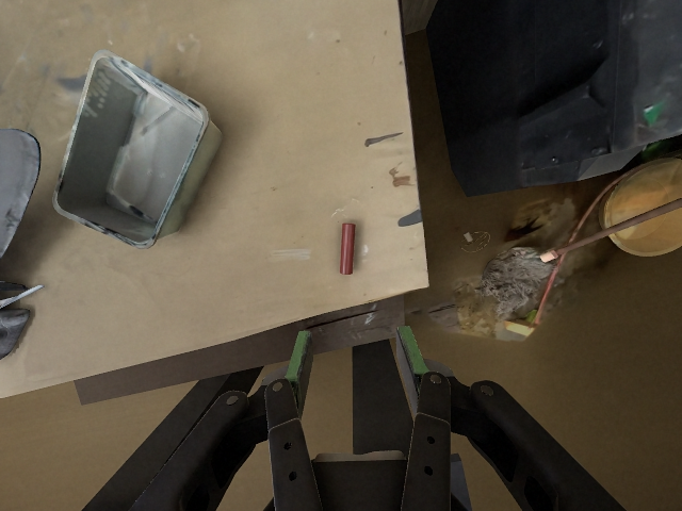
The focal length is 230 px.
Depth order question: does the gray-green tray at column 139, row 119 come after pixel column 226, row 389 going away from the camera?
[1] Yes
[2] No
[2]
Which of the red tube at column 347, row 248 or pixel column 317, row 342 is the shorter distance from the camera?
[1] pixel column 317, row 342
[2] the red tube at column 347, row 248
[2]
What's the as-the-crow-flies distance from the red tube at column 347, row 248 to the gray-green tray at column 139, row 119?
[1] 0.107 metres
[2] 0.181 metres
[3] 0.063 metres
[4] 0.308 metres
[4]
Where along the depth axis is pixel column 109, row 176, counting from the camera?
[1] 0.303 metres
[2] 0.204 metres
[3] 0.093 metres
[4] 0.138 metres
[1]
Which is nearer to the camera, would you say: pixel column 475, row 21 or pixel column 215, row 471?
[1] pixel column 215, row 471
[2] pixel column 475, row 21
[1]
